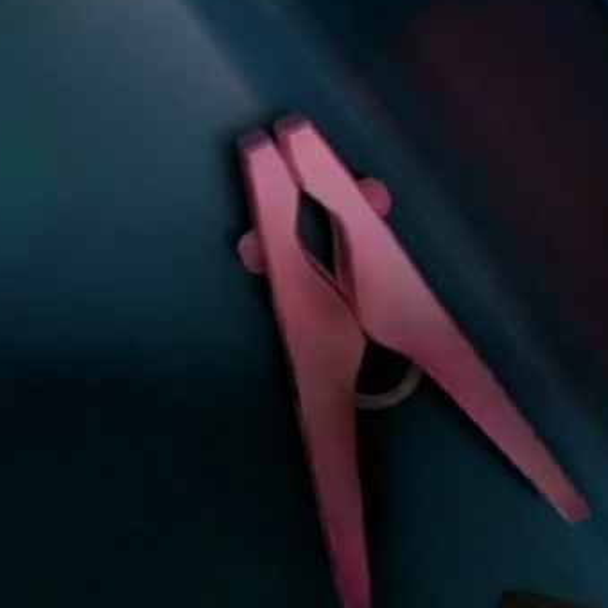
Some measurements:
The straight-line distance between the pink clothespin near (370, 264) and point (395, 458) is 1.2 in.
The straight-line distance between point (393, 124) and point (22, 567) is 2.6 in.
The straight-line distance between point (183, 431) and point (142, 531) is 0.5 in.
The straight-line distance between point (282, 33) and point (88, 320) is 1.5 in.
